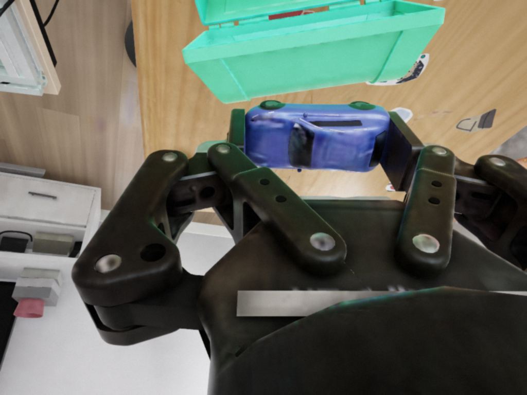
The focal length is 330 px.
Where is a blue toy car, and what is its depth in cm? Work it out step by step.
Location: (304, 141)
Opposite edges: (316, 170), (317, 104)
Size in the image = √((317 - 316)² + (170 - 104)²) = 66 px
Actual size ≈ 3.0 cm
Depth = focal length · actual size / size in the image = 330 · 3.0 / 66 = 15.0 cm
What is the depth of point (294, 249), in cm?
7.8
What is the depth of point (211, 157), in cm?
11.5
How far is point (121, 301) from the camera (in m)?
0.08
